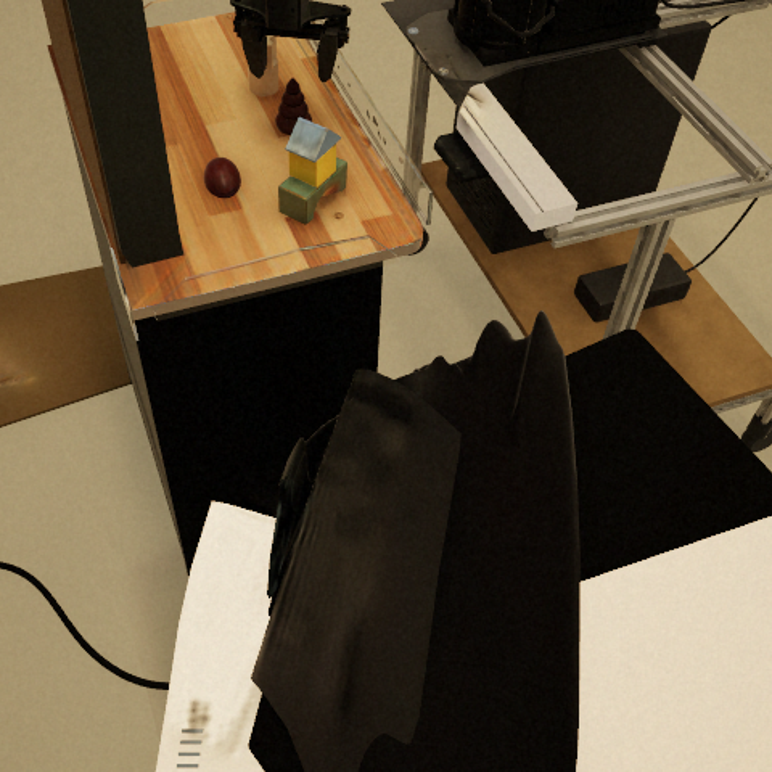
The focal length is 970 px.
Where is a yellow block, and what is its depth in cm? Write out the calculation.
Position in the image: (314, 176)
Endpoints: (289, 170), (335, 164)
Size in pixels = √((335 - 289)² + (170 - 164)²) = 46 px
Real size ≈ 3.9 cm
Depth = focal length · real size / size in pixels = 970 · 3.9 / 46 = 82.2 cm
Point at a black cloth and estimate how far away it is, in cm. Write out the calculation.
Position in the image: (467, 571)
Endpoints: (272, 541), (578, 541)
Size in pixels = 578 - 272 = 306 px
Real size ≈ 21.3 cm
Depth = focal length · real size / size in pixels = 970 · 21.3 / 306 = 67.5 cm
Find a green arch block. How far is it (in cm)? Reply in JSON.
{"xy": [291, 193], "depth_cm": 80.4}
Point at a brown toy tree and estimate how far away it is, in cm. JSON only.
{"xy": [290, 108], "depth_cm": 88.0}
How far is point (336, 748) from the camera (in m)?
0.568
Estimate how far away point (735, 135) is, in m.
0.900
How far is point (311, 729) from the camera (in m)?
0.574
